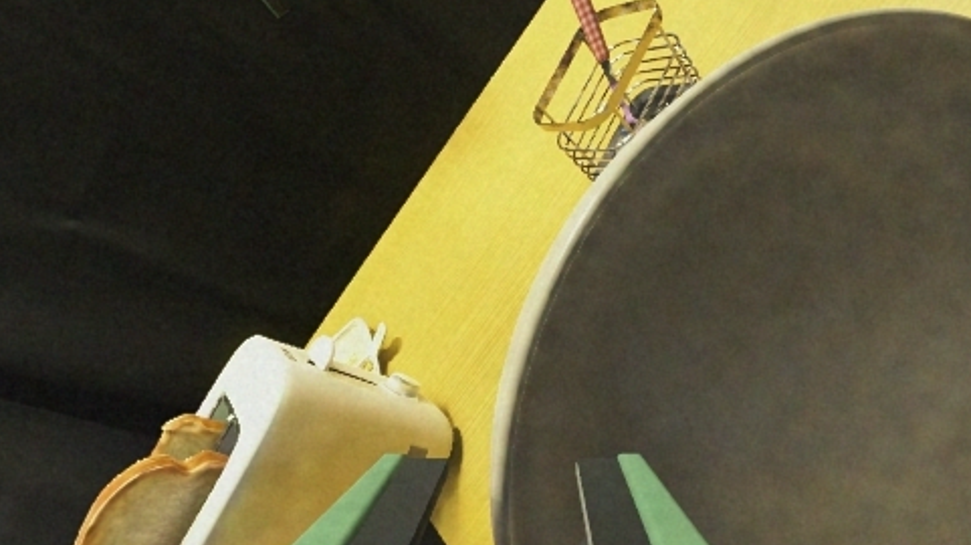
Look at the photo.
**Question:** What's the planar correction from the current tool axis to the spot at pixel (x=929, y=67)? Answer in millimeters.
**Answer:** Right by 107 millimetres / up by 96 millimetres

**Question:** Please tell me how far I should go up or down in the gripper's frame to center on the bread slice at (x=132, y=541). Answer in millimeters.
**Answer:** Down by 128 millimetres

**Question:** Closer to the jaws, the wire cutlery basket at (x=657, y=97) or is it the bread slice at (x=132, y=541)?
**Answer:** The bread slice

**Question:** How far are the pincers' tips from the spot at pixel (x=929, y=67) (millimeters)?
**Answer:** About 154 millimetres

